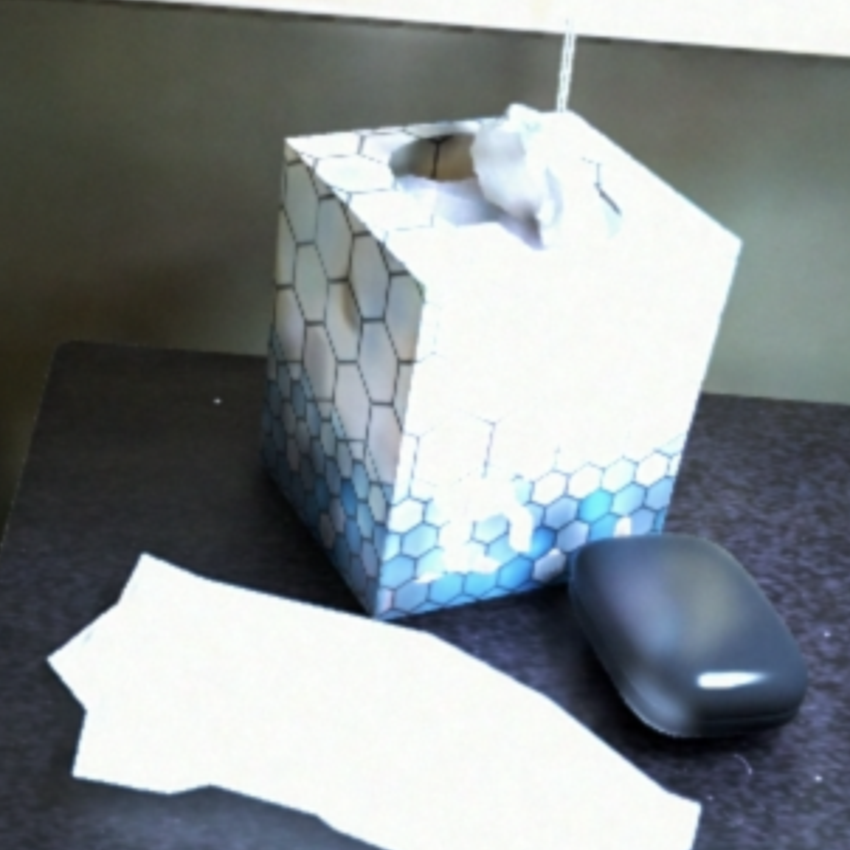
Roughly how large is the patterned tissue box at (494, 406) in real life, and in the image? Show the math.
True span ≈ 16.3 cm
Edges: (478, 599), (519, 107)
Apparent span = √((519 - 478)² + (599 - 107)²) = 494 px
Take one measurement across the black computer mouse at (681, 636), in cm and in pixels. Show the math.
True span ≈ 5.9 cm
Edges: (610, 677), (761, 591)
Apparent span = √((761 - 610)² + (677 - 591)²) = 174 px
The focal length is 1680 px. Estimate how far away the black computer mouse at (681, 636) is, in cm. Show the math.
Depth = focal length × true span / apparent span = 1680 × 5.9 / 174 = 57.0 cm
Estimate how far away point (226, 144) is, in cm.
76.0
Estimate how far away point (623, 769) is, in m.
0.520
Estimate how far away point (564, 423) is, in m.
0.546
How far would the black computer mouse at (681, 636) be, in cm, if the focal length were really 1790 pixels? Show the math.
Depth = focal length × true span / apparent span = 1790 × 5.9 / 174 = 60.7 cm
